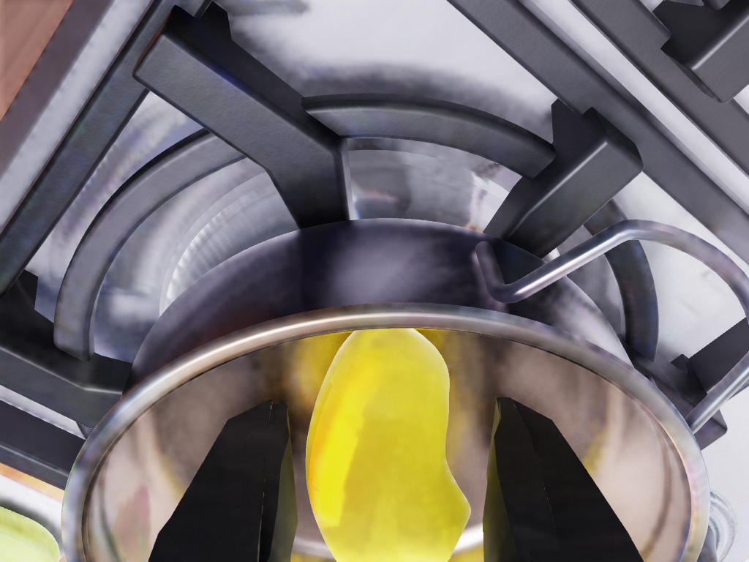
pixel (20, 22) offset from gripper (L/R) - left 6 centimeters
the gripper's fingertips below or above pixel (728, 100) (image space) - below
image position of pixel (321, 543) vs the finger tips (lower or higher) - lower
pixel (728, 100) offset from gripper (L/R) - right 5 centimeters
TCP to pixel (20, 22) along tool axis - 4 centimeters
